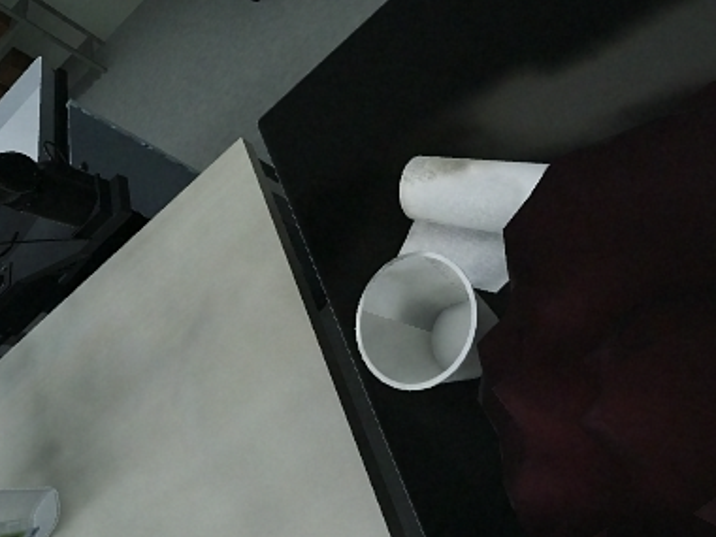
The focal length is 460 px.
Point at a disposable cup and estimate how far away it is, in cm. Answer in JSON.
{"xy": [436, 308], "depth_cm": 32.6}
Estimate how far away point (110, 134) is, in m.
1.159
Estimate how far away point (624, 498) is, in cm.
14.9
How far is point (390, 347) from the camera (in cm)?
28.6
